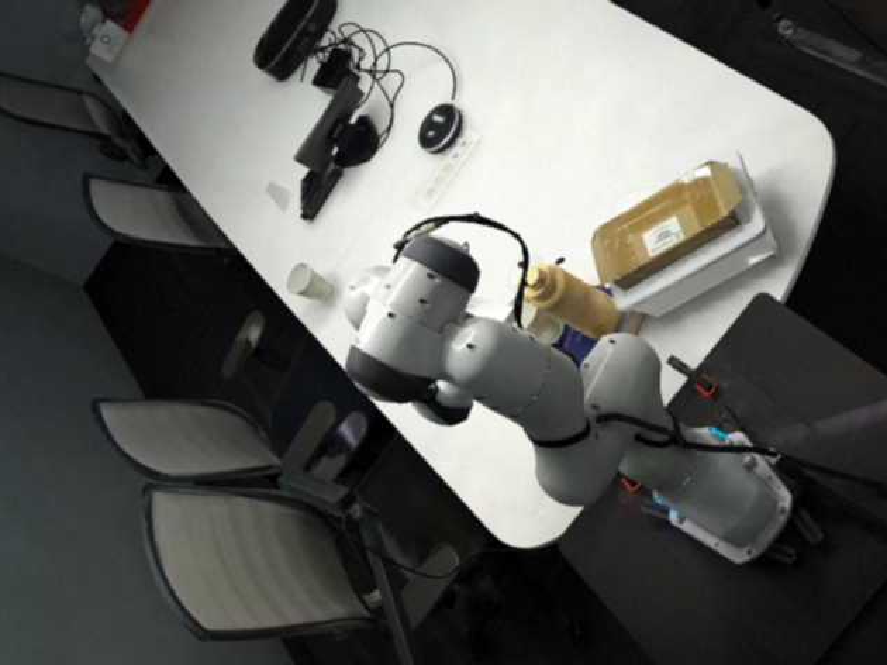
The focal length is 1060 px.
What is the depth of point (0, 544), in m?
2.968
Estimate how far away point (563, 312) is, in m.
2.051
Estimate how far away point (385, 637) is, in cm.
265.3
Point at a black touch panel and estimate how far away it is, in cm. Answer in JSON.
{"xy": [352, 152], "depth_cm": 296.7}
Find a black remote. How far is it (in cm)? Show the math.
Location: (307, 212)
Edge pixels: (305, 221), (338, 167)
Size in pixels = sqrt((338 - 305)^2 + (221 - 167)^2) = 63 px
True size: about 17.9 cm
Distance from the camera = focal length * true size / size in pixels = 1060 * 17.9 / 63 = 301.2 cm
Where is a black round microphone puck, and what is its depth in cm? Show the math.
Location: (435, 126)
Edge pixels: (429, 151), (452, 104)
Size in pixels = sqrt((452 - 429)^2 + (151 - 104)^2) = 52 px
True size: about 13.9 cm
Distance from the camera = focal length * true size / size in pixels = 1060 * 13.9 / 52 = 283.3 cm
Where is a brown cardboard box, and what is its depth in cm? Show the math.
Location: (613, 243)
Edge pixels: (595, 267), (737, 185)
Size in pixels = sqrt((737 - 595)^2 + (267 - 185)^2) = 164 px
True size: about 31.5 cm
Distance from the camera = focal length * true size / size in pixels = 1060 * 31.5 / 164 = 203.6 cm
